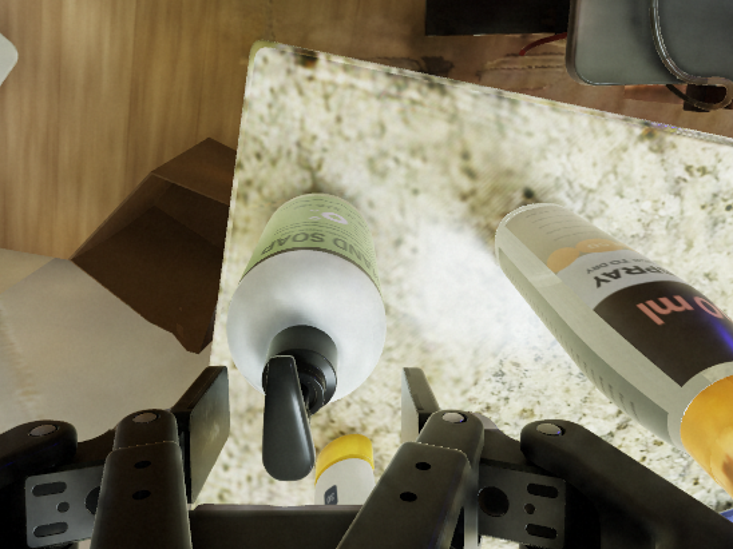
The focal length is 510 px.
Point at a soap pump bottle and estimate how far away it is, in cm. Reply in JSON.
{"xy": [308, 231], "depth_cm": 22.9}
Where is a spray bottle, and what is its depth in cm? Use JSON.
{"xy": [686, 346], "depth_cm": 16.0}
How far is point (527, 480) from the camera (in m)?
0.099
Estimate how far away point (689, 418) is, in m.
0.150
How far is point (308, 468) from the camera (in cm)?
14.1
